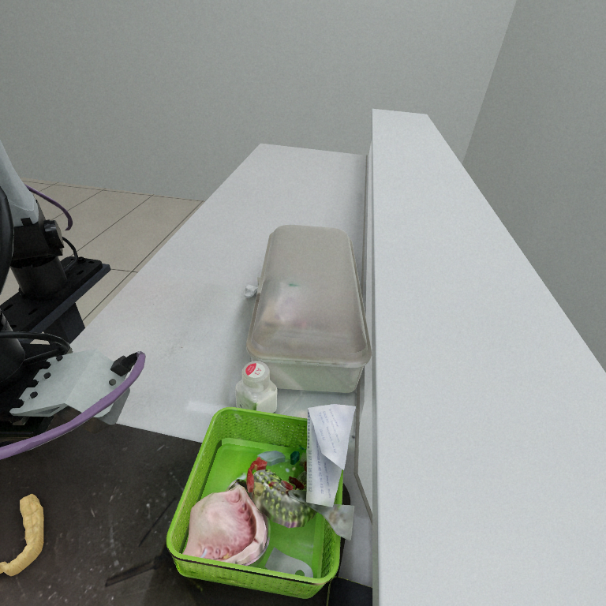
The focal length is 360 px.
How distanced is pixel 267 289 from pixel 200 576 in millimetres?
304

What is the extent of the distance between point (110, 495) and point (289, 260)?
34.7 cm

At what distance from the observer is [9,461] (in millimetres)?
364

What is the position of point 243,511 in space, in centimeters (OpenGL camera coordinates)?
(-5.4, -18.8, -32.2)

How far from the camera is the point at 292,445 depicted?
37.8cm

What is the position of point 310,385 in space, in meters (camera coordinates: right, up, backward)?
(0.009, -0.104, -0.451)

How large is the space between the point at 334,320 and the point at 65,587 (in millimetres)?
338

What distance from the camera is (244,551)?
0.939 feet

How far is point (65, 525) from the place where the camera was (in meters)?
0.32

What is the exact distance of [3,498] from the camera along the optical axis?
13.25 inches

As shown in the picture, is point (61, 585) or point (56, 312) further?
point (56, 312)

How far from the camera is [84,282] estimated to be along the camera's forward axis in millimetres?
612

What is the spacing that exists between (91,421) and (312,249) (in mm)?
370

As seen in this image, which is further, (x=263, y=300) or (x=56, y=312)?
(x=56, y=312)

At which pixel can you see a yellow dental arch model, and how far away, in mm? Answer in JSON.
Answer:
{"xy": [30, 519], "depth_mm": 315}

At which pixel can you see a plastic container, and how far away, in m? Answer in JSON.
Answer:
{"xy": [303, 267], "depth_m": 0.512}

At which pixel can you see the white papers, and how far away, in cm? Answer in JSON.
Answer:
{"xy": [323, 480], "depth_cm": 30.5}

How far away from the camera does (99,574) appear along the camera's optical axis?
0.30m

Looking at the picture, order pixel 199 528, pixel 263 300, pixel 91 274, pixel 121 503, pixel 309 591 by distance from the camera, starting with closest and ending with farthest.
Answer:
1. pixel 309 591
2. pixel 199 528
3. pixel 121 503
4. pixel 263 300
5. pixel 91 274

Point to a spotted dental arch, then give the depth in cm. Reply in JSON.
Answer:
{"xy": [263, 488], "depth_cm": 31.5}

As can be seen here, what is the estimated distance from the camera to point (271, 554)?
0.30 metres
